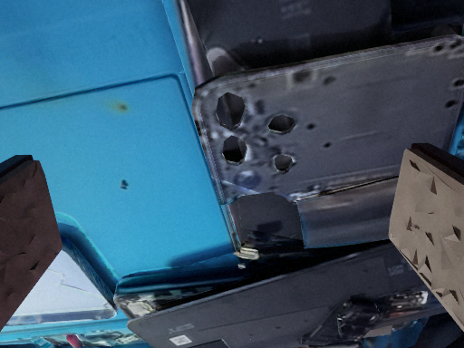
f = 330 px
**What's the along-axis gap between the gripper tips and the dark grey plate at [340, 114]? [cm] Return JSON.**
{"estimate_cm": 2.4}

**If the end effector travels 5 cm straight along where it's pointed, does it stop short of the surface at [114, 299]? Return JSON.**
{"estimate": true}

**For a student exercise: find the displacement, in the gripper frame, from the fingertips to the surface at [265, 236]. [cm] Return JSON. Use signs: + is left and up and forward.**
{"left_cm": -1.8, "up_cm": -4.8, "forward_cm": 5.6}

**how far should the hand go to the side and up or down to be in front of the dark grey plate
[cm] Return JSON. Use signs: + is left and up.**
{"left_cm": -3.2, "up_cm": 1.4}

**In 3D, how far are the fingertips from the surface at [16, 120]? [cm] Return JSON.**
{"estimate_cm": 8.4}

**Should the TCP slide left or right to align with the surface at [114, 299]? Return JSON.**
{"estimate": "left"}

